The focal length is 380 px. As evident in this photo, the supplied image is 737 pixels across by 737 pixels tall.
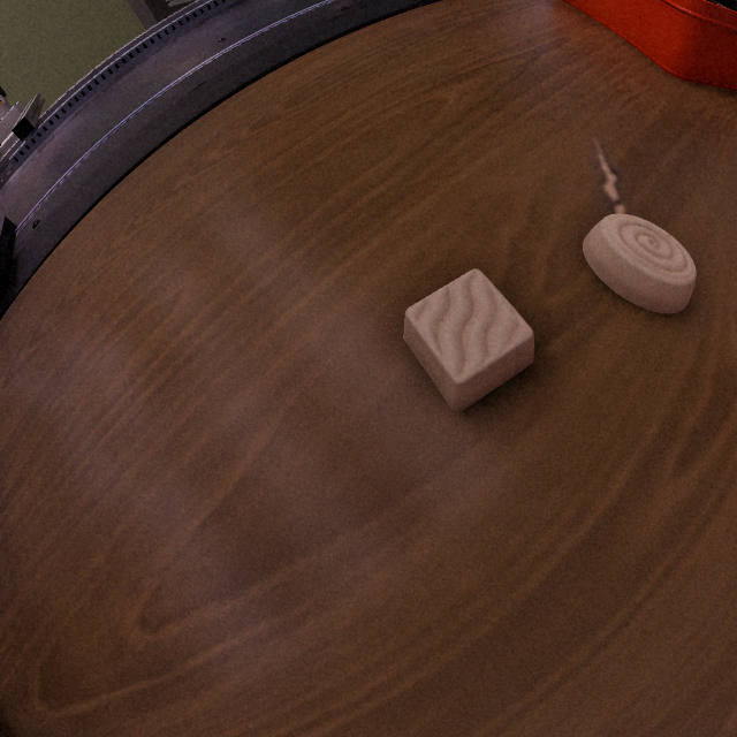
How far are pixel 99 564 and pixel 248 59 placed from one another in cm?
35.3

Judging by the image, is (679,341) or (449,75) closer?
(679,341)

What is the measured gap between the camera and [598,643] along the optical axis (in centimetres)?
6.8

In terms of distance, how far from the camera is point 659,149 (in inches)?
4.63

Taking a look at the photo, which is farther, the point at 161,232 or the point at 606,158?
the point at 161,232

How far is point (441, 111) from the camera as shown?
149 mm

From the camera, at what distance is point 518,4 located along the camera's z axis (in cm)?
20.2

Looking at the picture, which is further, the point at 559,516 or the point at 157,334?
the point at 157,334

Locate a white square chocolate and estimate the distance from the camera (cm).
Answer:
(442, 328), 9.1 cm

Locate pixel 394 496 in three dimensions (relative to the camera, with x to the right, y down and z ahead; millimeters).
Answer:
(7, 33, 95)

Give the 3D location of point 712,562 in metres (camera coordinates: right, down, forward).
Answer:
(0.095, 0.054, 0.066)

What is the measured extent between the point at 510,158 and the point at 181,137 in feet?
0.672

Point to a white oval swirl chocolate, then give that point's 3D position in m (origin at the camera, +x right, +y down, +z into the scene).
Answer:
[669, 282], at (0.087, -0.025, 0.085)

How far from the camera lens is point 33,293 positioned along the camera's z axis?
0.603ft

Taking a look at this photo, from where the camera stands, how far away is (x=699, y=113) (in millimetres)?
122

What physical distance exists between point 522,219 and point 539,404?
0.065m

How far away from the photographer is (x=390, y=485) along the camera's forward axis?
0.317 feet

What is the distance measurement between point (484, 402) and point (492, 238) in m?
0.056

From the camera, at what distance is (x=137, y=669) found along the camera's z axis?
88 mm
